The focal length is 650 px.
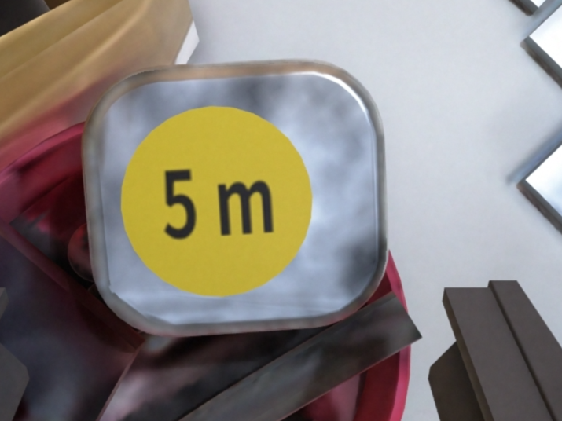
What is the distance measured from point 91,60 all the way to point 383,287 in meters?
0.088

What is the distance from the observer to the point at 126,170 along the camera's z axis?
0.416 feet

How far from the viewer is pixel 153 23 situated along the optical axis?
157mm

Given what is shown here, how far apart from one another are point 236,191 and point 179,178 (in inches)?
0.46

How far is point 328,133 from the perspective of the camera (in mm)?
129

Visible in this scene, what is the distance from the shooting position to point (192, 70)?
127mm

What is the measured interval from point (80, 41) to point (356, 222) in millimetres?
69

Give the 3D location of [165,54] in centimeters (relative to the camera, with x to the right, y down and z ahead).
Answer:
(-3.3, -4.5, 18.6)

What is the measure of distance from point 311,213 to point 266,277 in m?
0.016

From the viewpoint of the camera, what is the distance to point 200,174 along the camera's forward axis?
128mm

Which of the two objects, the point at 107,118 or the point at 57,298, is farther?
the point at 57,298

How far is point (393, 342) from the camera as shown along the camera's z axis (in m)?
0.145

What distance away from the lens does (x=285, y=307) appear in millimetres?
132

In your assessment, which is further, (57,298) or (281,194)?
(57,298)

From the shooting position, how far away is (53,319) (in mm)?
150

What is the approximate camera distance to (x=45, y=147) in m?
0.157

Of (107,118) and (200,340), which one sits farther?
(200,340)

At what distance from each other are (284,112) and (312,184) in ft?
0.050

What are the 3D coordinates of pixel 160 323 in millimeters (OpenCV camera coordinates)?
(-24, 23, 130)

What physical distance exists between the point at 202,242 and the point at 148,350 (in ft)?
0.176

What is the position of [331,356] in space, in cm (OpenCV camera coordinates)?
(1.1, 3.3, 14.5)
